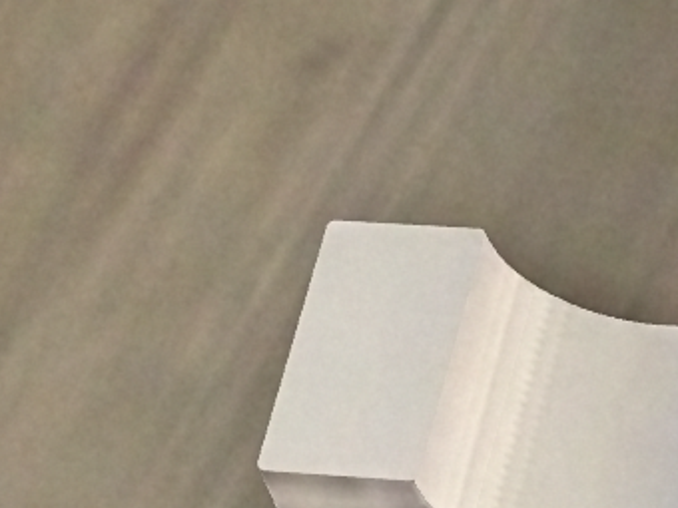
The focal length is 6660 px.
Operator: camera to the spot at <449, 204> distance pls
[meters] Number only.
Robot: 0.685
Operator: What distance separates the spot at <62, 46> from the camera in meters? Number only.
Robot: 0.710
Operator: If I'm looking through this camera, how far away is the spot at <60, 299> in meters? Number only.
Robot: 0.690
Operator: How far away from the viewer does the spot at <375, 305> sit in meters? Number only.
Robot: 0.641
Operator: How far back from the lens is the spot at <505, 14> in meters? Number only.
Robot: 0.697
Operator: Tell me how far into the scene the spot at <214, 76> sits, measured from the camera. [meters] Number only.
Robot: 0.702
